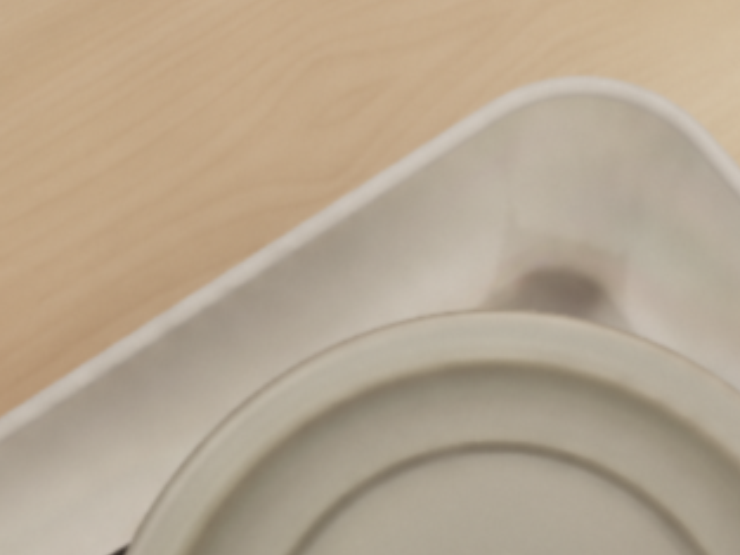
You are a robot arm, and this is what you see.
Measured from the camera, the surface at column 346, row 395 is 7.9cm away.
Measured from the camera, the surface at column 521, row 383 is 7.9cm away.
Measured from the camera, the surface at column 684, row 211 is 14.0cm away.
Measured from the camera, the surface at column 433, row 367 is 7.8cm away.
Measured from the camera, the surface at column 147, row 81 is 25.3cm away.
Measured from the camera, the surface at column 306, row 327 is 15.8cm away.
